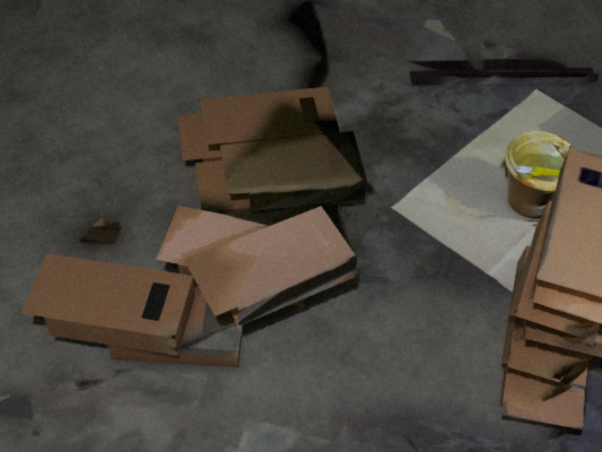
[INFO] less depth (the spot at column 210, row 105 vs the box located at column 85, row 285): box located at column 85, row 285
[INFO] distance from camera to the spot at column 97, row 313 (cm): 164
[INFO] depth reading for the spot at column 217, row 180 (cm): 191
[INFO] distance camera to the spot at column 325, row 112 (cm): 195
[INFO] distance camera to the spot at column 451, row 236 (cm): 191
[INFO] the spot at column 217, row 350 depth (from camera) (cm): 167
